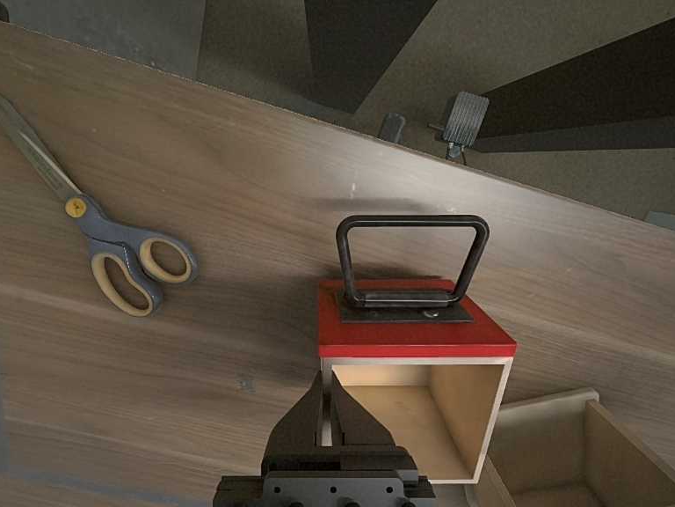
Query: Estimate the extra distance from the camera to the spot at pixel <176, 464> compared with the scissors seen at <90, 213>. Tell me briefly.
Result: Roughly 11.4 centimeters.
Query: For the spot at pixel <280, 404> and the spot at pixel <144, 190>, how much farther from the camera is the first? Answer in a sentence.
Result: That's about 8.2 centimeters.
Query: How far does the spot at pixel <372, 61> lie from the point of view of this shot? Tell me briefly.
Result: Maybe 47.4 centimeters.
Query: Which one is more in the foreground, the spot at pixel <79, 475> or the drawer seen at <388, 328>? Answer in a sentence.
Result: The drawer seen at <388, 328> is nearer the lens.
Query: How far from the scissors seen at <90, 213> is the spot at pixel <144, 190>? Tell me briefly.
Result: Roughly 4.5 centimeters in a straight line.
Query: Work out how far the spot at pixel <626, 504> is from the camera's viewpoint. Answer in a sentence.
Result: I'd say 29.5 centimeters.
